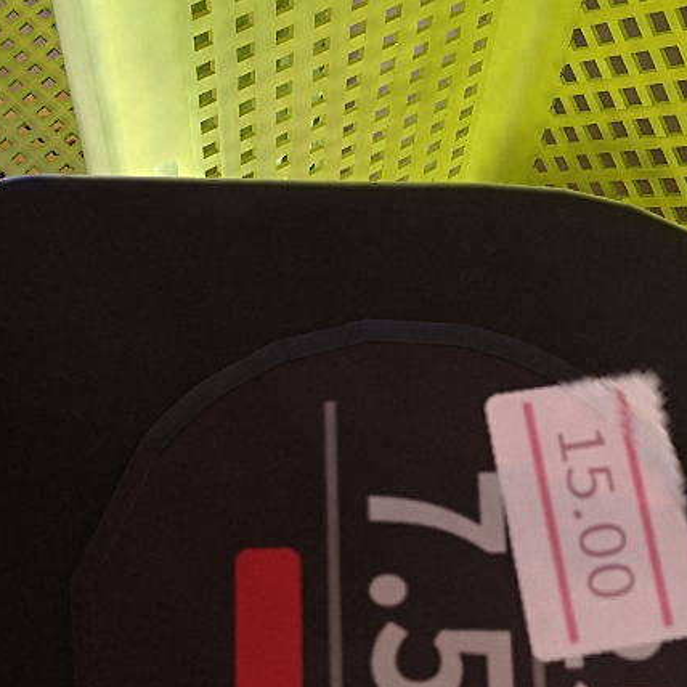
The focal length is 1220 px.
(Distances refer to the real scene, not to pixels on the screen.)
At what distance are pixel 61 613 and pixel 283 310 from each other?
30 mm

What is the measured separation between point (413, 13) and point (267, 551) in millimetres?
236

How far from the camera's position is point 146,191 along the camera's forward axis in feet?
0.344

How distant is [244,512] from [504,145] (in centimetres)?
30.7

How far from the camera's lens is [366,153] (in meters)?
0.348

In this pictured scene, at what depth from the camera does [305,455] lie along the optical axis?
9.9cm

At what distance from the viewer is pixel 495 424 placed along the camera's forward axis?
3.97 inches

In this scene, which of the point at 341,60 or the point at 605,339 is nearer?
the point at 605,339

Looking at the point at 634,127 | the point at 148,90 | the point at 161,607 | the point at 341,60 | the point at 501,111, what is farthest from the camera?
the point at 501,111

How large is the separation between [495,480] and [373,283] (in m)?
0.020

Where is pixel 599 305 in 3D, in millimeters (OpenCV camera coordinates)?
(22, -3, 105)

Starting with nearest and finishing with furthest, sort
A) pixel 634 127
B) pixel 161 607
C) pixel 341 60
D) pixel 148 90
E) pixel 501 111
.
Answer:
1. pixel 161 607
2. pixel 148 90
3. pixel 341 60
4. pixel 634 127
5. pixel 501 111

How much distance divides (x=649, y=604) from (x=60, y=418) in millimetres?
50

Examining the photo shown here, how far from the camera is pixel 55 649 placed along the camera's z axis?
94 millimetres

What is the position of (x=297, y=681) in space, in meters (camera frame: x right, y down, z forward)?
(-0.004, 0.026, 0.094)

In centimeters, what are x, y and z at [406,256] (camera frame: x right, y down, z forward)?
(0.5, -0.8, 10.5)

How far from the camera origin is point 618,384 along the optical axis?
0.103 m

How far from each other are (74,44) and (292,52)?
56 millimetres

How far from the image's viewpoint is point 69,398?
0.327 feet

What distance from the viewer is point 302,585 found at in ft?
0.316

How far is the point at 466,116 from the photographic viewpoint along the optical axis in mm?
365

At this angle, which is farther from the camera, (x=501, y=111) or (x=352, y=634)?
(x=501, y=111)
